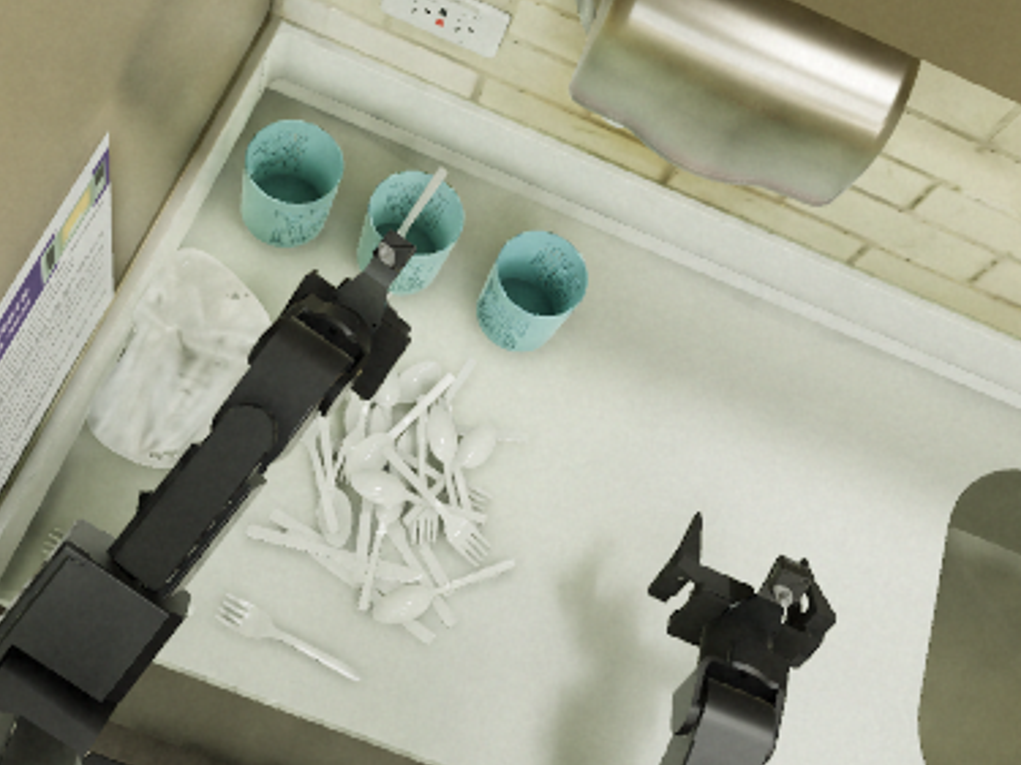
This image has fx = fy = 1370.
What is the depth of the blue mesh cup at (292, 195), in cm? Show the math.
True size ≈ 12.7 cm
Opposite edges: (292, 120), (292, 247)
Size in pixels = 247 - 120 = 127 px
Distance from the camera = focal length × true size / size in pixels = 1370 × 12.7 / 127 = 137.0 cm
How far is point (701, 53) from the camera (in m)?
1.026
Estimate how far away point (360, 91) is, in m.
1.424
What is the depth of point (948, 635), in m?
1.611
